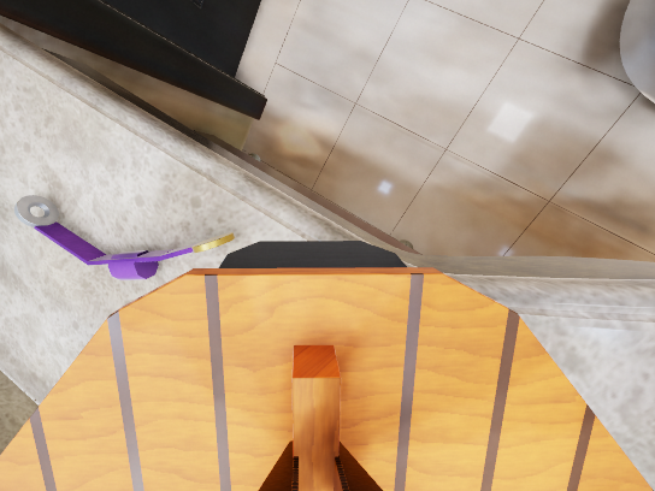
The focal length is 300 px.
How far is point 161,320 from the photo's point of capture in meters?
0.07

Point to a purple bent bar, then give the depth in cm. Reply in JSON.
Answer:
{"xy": [140, 262], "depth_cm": 21.9}

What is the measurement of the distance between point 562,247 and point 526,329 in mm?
995

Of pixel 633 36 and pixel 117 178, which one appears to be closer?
pixel 117 178

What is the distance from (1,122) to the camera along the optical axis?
252mm

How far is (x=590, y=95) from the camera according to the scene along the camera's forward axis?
0.81 meters

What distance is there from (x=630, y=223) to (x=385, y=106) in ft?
2.30

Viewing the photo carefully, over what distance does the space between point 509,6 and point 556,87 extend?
0.769ft

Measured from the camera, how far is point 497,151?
873 mm

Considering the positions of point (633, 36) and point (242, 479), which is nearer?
point (242, 479)

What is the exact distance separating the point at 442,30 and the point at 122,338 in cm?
104.4

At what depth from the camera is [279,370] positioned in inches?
2.85

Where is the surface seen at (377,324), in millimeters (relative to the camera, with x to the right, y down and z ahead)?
(11, 19, 73)

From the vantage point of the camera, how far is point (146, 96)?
1.971 ft

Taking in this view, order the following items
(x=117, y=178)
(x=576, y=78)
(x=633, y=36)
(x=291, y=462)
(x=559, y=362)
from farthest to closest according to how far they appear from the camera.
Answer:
(x=576, y=78)
(x=633, y=36)
(x=117, y=178)
(x=559, y=362)
(x=291, y=462)

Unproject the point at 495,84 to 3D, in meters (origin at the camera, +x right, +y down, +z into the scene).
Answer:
(0.430, -0.424, 0.844)

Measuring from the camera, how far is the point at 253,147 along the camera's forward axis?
1037 mm

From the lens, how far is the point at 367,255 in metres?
0.08
